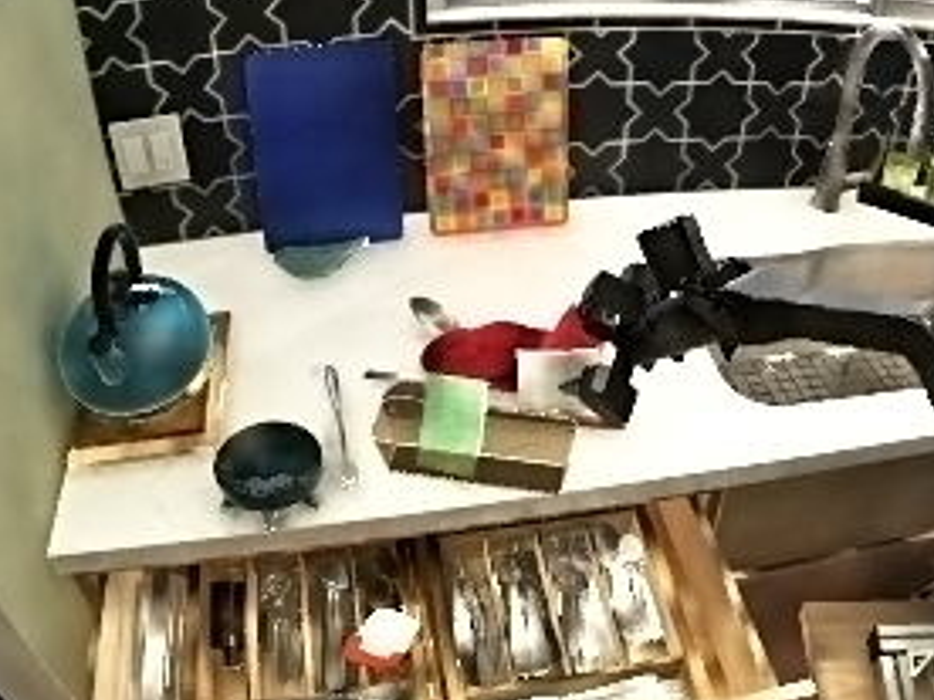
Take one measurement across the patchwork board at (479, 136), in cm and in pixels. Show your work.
Actual size ≈ 22.9 cm
Edge pixels: (423, 139), (568, 133)
Size in the image = √((568 - 423)² + (139 - 133)²) = 145 px
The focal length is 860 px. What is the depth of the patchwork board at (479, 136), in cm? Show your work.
Distance from the camera = focal length · actual size / size in the image = 860 · 22.9 / 145 = 135.8 cm
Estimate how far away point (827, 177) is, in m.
1.444
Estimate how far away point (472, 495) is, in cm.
95.3
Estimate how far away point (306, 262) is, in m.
1.271
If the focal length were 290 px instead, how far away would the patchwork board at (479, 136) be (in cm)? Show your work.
Distance from the camera = focal length · actual size / size in the image = 290 · 22.9 / 145 = 45.8 cm
